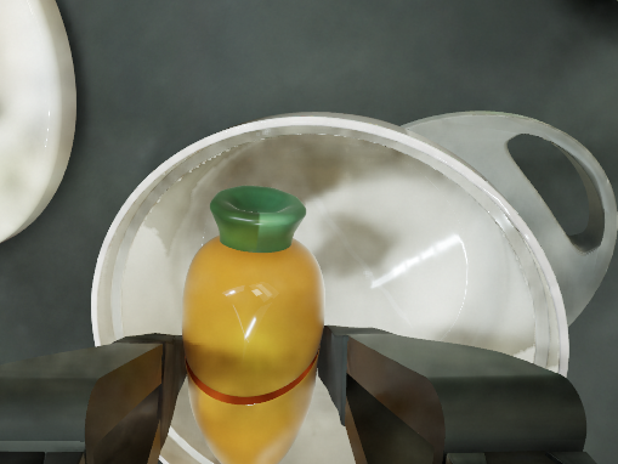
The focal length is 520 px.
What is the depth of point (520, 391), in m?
0.072
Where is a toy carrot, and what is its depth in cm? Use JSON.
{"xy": [264, 276], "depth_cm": 11.4}
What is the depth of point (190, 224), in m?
0.181
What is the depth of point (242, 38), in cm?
16.0
